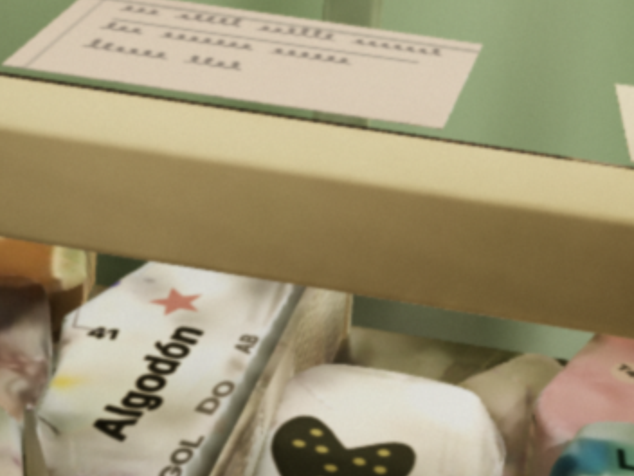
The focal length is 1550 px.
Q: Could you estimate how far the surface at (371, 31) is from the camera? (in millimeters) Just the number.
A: 359
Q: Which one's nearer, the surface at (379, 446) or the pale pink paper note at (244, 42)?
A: pale pink paper note at (244, 42)
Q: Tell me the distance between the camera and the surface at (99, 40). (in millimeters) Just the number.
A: 340
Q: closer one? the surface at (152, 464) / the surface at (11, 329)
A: surface at (152, 464)
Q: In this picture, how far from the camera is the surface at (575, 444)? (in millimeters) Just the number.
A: 569
